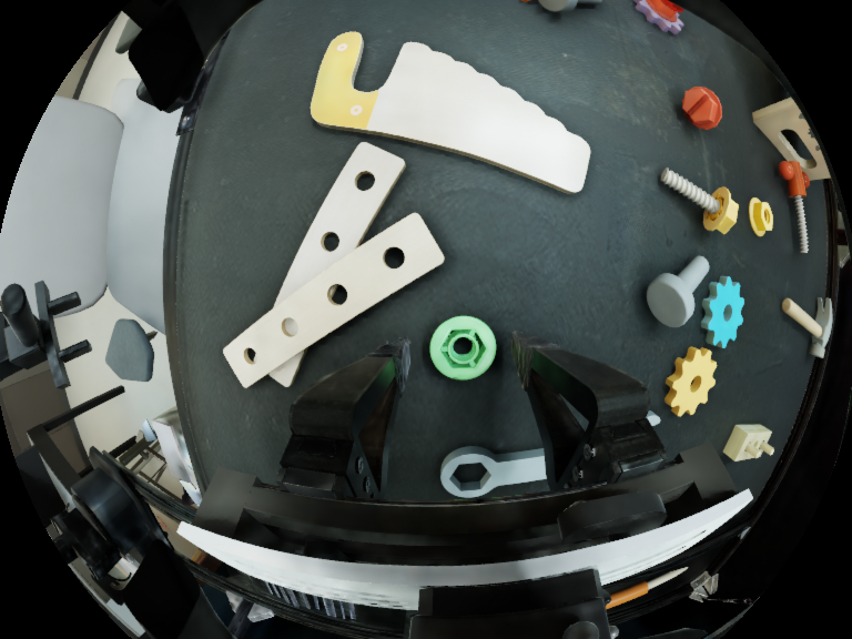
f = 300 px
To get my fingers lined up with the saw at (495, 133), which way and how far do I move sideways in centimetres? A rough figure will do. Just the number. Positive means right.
+2
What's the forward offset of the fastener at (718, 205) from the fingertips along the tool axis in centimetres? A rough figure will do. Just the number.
2
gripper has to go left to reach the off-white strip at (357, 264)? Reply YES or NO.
YES
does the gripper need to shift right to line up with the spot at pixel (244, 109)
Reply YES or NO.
NO
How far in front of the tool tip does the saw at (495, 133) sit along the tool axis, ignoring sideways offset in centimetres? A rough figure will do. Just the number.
5
